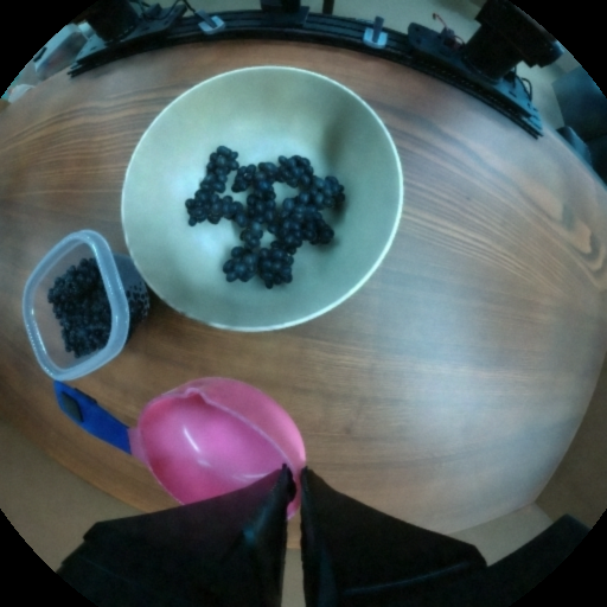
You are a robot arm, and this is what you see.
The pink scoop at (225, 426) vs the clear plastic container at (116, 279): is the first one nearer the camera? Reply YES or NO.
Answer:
YES.
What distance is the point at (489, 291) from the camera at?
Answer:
Looks like 23.8 cm.
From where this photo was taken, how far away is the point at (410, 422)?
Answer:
It's roughly 25.5 cm from the lens.
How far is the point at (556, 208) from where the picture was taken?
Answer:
Close to 22.6 cm.
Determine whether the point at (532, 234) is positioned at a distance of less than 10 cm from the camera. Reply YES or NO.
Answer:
NO.
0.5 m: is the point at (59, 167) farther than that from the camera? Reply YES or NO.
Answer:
NO.
